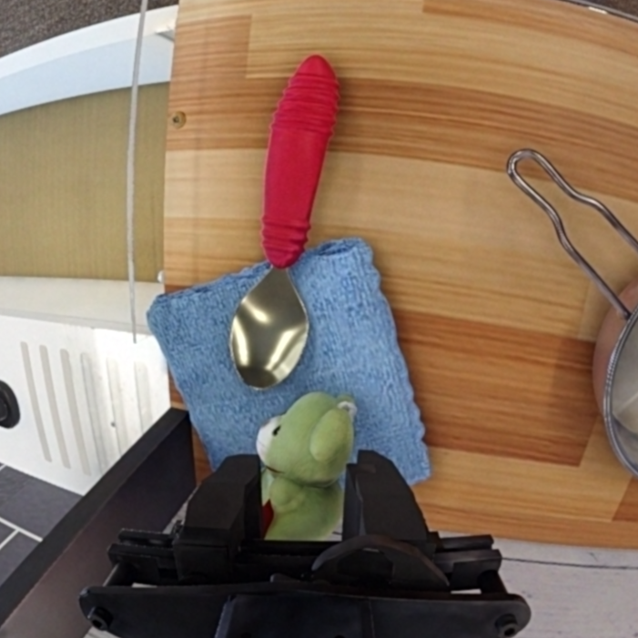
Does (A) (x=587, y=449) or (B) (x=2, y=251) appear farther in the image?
(B) (x=2, y=251)

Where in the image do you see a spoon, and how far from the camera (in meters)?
[310,94], 0.152 meters

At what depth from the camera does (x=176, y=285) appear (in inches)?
7.78

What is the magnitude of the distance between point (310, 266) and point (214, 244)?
0.045 meters

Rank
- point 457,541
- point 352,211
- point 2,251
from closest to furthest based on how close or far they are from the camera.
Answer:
point 457,541 → point 352,211 → point 2,251

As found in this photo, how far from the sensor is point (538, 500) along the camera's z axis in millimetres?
183

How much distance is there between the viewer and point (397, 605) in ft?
0.241

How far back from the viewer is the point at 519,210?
0.156 metres

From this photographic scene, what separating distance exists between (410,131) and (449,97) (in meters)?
0.020

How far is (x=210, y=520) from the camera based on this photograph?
95 millimetres

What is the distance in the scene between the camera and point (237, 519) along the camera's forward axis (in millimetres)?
98

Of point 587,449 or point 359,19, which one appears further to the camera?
point 587,449

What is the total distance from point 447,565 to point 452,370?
0.098 m

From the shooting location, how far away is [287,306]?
0.178 metres

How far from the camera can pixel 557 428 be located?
6.81 inches

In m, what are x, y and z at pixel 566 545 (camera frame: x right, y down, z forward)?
(0.127, 0.112, 0.186)

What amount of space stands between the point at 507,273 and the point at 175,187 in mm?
141

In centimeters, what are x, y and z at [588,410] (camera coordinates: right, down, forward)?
(11.6, 3.6, 16.8)
